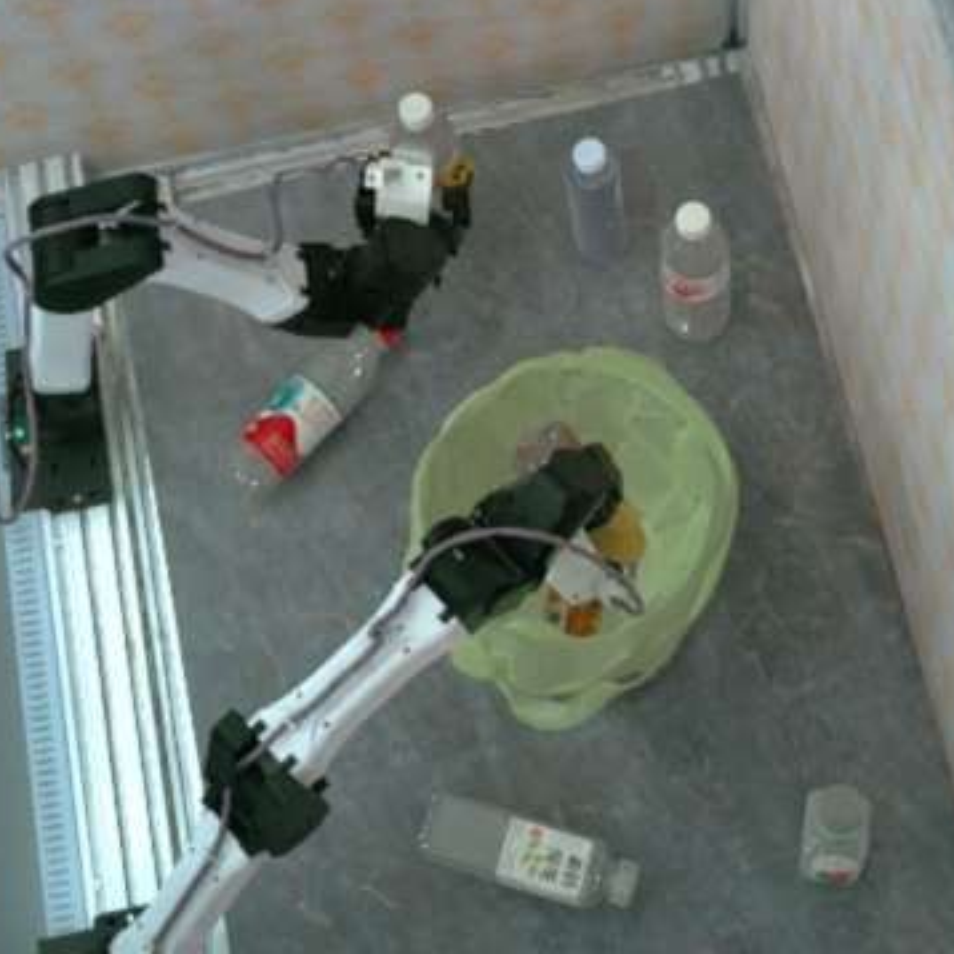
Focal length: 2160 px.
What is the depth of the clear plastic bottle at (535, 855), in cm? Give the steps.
Real size ≈ 18.6 cm
Opposite edges: (423, 821), (617, 880)
Size in the image = √((617 − 423)² + (880 − 821)²) = 203 px
Depth = focal length × real size ÷ size in the image = 2160 × 18.6 ÷ 203 = 197.9 cm
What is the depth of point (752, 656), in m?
2.086
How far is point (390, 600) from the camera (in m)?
1.736
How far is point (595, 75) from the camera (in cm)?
240.7
